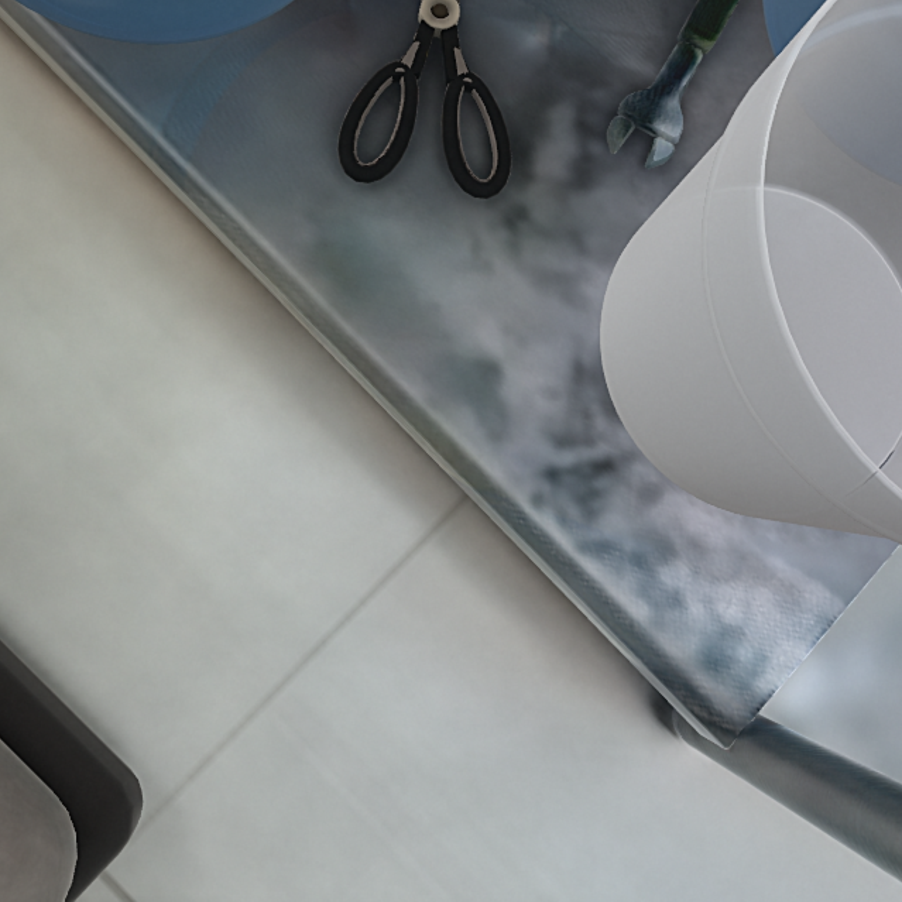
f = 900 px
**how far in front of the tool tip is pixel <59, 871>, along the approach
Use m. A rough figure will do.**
0.22 m.

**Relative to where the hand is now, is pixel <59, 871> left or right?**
For pixel <59, 871>, it's left.

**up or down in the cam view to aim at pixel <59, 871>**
Down, toward pixel <59, 871>.

